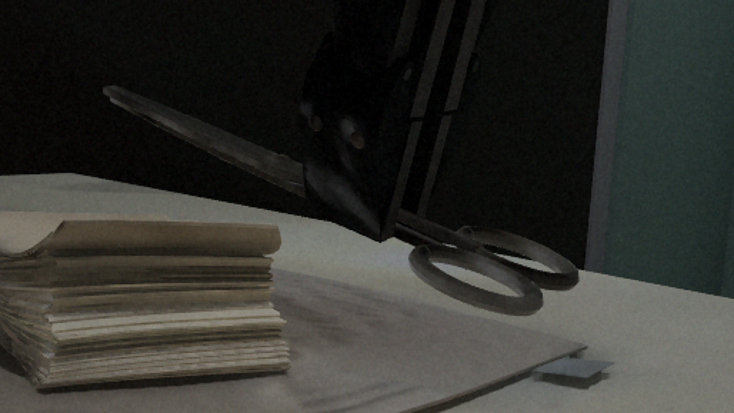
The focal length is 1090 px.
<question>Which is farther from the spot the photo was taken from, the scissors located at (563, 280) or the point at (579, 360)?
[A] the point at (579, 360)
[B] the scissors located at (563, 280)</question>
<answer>A</answer>
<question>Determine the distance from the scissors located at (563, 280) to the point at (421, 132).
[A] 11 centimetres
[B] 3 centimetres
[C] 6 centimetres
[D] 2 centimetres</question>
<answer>C</answer>
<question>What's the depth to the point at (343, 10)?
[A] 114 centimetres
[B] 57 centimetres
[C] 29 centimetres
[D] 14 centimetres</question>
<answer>C</answer>
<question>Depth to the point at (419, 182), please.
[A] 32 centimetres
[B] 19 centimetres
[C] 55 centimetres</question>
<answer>A</answer>
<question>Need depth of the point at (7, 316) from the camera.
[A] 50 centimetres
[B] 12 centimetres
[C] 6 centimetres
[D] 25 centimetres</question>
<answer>A</answer>
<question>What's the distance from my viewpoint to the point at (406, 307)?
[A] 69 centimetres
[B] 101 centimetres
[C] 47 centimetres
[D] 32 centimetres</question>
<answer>A</answer>
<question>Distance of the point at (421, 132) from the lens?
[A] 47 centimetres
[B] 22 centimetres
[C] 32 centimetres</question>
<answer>C</answer>
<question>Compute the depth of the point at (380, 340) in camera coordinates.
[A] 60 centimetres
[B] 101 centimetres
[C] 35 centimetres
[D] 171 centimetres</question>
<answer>A</answer>
